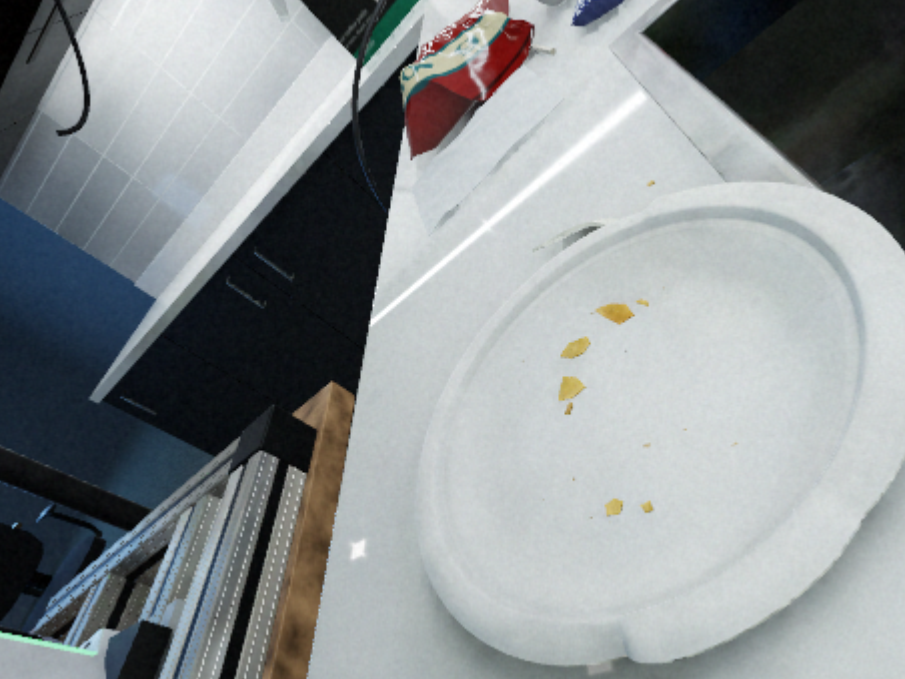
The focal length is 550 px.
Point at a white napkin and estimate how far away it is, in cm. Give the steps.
Location: (471, 157)
Endpoints: (418, 208), (544, 80)
Size in the image = √((544 − 418)² + (208 − 80)²) = 180 px
Real size ≈ 12.1 cm
Depth = focal length × real size ÷ size in the image = 550 × 12.1 ÷ 180 = 37.0 cm
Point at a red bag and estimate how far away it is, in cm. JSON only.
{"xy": [477, 37], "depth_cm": 45.1}
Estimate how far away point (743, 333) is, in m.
0.147
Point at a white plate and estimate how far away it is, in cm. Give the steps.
Location: (691, 471)
Endpoints: (470, 632), (878, 224)
Size in the image = √((878 − 470)² + (632 − 224)²) = 577 px
Real size ≈ 13.6 cm
Depth = focal length × real size ÷ size in the image = 550 × 13.6 ÷ 577 = 13.0 cm
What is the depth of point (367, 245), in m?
1.512
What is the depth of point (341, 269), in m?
1.562
